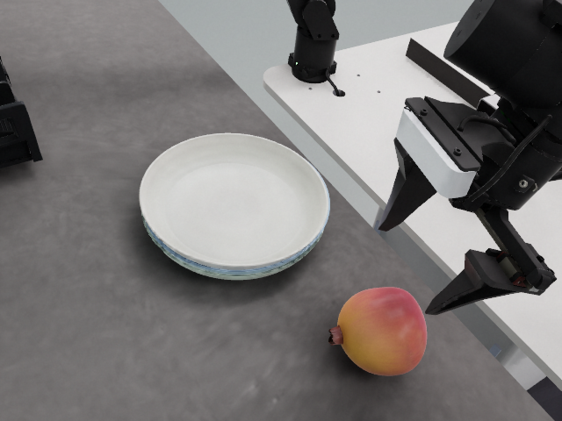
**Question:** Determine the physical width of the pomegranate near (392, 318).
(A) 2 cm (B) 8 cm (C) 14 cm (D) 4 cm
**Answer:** B

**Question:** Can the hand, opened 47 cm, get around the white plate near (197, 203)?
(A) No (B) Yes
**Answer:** B

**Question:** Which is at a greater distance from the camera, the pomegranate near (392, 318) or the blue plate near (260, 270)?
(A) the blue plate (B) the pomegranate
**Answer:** A

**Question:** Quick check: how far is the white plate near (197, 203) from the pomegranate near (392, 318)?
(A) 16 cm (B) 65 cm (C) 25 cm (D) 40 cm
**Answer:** C

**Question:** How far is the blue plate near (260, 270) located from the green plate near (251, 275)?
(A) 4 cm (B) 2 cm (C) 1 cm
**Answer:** C

